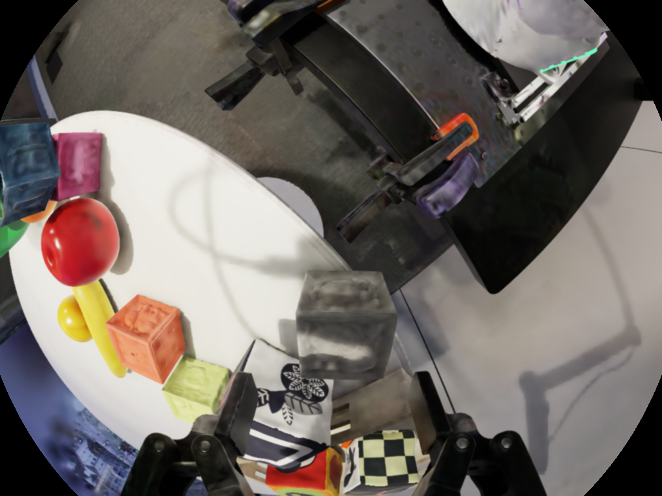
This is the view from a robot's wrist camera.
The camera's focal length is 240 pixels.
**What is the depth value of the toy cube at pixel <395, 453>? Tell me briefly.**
Estimated at 0.205 metres.

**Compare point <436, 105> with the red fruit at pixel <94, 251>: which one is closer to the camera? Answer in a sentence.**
The red fruit at pixel <94, 251> is nearer.

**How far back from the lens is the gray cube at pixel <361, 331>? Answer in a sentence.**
The camera is 0.128 metres from the gray cube at pixel <361, 331>.

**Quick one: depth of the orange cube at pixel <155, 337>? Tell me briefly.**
Close to 0.148 metres.

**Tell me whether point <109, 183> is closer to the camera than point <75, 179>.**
No.

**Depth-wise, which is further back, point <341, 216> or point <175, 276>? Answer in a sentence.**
Point <341, 216> sits farther back.

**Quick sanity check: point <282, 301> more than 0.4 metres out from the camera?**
No.

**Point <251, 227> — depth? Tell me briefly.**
0.163 metres or so.

